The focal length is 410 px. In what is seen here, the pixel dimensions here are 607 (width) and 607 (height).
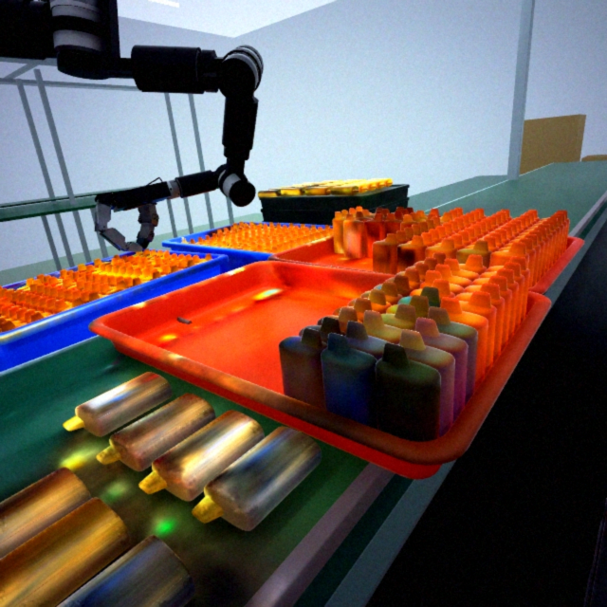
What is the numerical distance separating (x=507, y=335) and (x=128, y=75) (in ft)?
2.816

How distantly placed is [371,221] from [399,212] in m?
0.056

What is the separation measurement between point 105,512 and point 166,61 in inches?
31.86

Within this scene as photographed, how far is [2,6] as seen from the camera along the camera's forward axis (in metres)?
0.748

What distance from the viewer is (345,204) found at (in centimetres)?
114.1

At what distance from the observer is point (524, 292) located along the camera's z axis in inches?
16.83

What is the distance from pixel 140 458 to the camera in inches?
11.54

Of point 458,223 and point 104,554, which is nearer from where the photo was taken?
point 104,554

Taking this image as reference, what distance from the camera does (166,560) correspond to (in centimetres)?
20.7

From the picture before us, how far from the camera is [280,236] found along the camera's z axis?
1.039m

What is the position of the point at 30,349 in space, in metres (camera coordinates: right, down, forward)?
(-0.398, 0.067, 0.600)

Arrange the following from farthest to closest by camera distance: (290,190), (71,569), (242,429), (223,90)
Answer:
1. (290,190)
2. (223,90)
3. (242,429)
4. (71,569)

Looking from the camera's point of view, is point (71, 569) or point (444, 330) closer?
point (71, 569)

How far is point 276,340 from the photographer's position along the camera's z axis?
0.492 m

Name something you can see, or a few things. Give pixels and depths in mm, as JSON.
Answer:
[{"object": "brownish-silver container", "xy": [119, 409], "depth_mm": 349}, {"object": "red tray", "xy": [232, 357], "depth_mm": 459}]

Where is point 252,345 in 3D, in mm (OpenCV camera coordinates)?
(-60, 50, 483)

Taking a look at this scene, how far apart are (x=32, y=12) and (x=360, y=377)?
0.930 m

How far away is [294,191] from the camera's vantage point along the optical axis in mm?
1244
